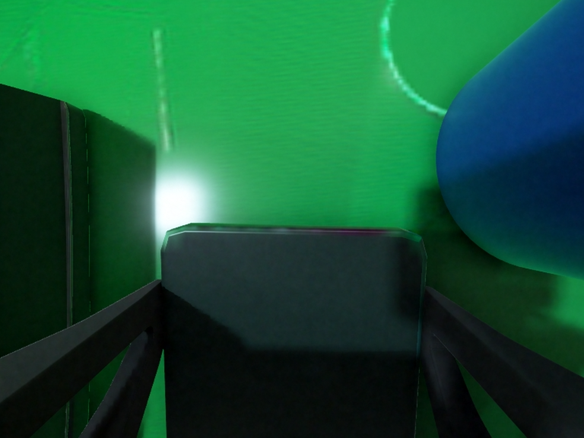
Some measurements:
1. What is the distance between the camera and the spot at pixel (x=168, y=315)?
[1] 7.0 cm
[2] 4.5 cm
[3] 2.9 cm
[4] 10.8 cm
[4] 10.8 cm
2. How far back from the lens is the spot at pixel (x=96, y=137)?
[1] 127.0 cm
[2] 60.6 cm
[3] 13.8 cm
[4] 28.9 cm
[3] 13.8 cm
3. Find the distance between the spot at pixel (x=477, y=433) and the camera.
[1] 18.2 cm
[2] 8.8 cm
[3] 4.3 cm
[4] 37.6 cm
[2] 8.8 cm
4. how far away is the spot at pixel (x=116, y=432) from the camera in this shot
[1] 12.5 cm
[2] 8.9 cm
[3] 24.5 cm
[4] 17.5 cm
[2] 8.9 cm
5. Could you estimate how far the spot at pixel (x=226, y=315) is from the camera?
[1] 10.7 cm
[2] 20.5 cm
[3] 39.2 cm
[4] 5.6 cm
[1] 10.7 cm
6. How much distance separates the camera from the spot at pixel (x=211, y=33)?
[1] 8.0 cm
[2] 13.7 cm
[2] 13.7 cm
